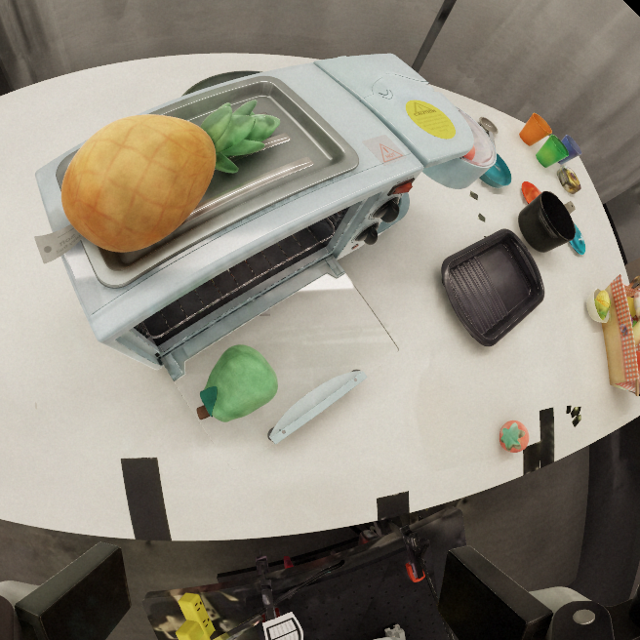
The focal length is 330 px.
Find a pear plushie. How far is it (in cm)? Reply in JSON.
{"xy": [235, 371], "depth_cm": 30.1}
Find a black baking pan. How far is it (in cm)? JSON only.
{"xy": [513, 289], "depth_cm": 50.1}
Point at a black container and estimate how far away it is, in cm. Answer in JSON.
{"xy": [548, 213], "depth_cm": 52.1}
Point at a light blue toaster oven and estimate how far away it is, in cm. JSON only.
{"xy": [327, 332], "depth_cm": 38.3}
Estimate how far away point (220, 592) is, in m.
0.383
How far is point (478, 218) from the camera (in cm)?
52.3
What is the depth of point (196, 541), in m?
1.008
